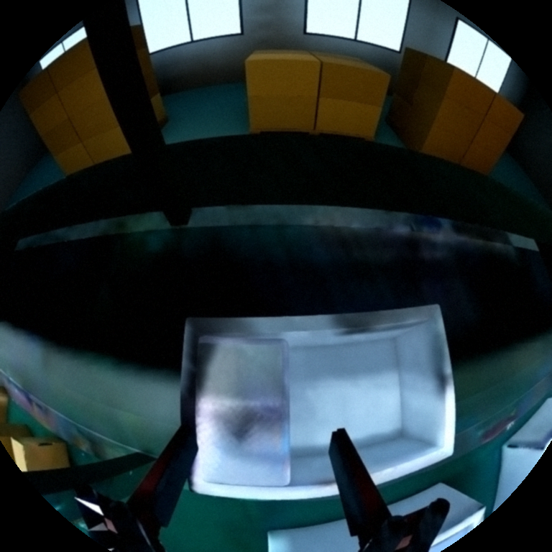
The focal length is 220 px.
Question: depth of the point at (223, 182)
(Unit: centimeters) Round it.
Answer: 44 centimeters

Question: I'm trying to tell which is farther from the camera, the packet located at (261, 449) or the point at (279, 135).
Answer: the point at (279, 135)

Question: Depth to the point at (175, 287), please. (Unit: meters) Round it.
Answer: 0.33 meters

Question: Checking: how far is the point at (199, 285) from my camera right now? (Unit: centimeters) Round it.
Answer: 33 centimeters

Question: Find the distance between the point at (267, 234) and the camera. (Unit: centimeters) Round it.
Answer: 37 centimeters

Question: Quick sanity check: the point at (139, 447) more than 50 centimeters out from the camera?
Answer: no

